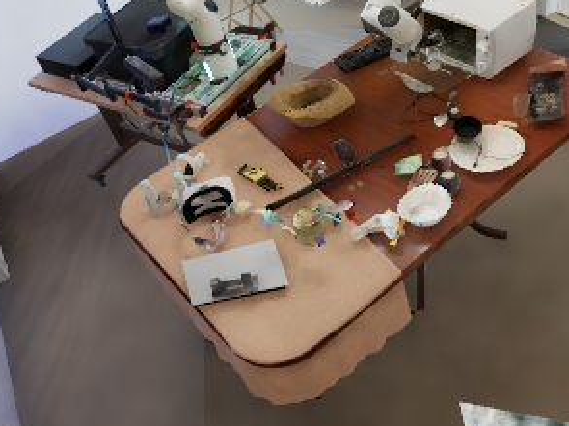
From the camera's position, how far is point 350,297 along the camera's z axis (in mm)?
1545

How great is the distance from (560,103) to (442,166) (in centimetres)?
47.4

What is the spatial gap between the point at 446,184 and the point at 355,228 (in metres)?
0.298

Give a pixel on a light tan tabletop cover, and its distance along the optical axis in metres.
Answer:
(292, 320), 1.535 metres

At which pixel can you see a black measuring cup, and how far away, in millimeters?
(463, 124), 1866 millimeters

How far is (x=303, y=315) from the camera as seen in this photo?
1540 mm

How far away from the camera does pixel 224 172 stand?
2.074 meters

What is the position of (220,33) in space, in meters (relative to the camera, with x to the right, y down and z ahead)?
(-0.243, -0.679, 2.239)

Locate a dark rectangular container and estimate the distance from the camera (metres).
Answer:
(541,95), 1.949 metres

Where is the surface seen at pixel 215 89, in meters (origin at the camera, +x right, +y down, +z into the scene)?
(-0.273, -0.480, 2.283)

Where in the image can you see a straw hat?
(294, 101)

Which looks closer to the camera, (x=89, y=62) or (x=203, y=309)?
(x=203, y=309)

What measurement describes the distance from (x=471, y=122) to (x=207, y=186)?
876 millimetres

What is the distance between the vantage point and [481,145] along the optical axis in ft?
6.008

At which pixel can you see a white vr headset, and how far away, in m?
[220,189], 1.849 m

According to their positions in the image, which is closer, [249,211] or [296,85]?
[249,211]

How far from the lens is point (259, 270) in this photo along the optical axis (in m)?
1.657

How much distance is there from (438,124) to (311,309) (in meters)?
0.837

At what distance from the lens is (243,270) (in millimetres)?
1672

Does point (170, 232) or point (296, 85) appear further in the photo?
point (296, 85)

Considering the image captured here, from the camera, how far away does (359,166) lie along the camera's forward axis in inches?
74.89

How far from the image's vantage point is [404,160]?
187.1 centimetres
